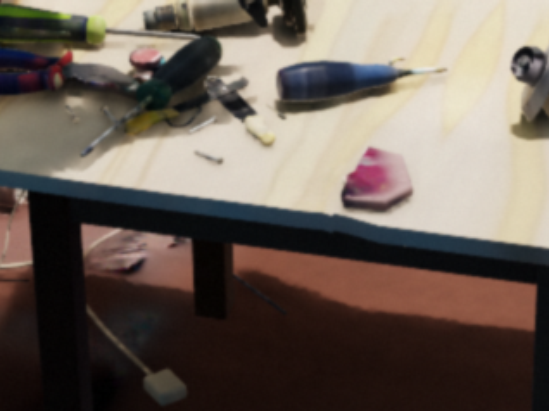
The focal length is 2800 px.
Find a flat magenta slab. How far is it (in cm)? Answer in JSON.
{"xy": [368, 183], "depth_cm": 243.5}
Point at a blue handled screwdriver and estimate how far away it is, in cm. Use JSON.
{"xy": [340, 80], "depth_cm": 256.6}
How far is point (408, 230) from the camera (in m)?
2.395
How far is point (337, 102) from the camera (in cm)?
257.7
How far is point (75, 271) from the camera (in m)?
2.591
